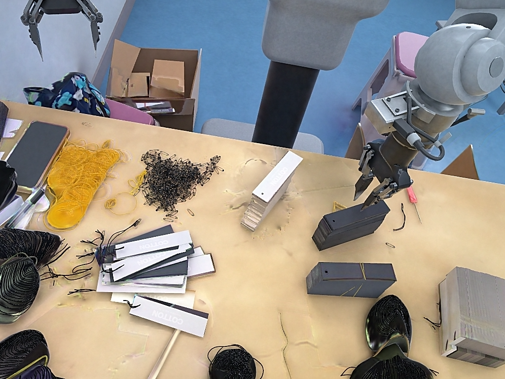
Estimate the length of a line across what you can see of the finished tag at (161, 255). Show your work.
Physical size ≈ 13.5 cm
Opposite edges: (113, 273), (189, 245)
Size in the image = √((189 - 113)² + (273 - 245)²) = 81 px
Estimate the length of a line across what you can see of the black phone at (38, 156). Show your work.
Physical size ≈ 8.5 cm
Opposite edges: (15, 144), (53, 165)
Size in the image = √((53 - 15)² + (165 - 144)²) = 43 px
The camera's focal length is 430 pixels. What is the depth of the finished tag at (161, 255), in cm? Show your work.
Distance from the camera = focal length · physical size / size in the image = 430 · 13.5 / 81 = 71.7 cm
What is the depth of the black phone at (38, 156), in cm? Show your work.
Distance from the camera = focal length · physical size / size in the image = 430 · 8.5 / 43 = 85.0 cm
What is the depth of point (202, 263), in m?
0.75
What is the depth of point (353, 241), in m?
0.83
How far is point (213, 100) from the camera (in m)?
2.10
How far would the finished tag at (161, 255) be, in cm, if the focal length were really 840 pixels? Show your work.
Distance from the camera = focal length · physical size / size in the image = 840 · 13.5 / 81 = 140.0 cm
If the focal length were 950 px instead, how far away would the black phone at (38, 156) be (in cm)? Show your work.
Distance from the camera = focal length · physical size / size in the image = 950 · 8.5 / 43 = 187.8 cm
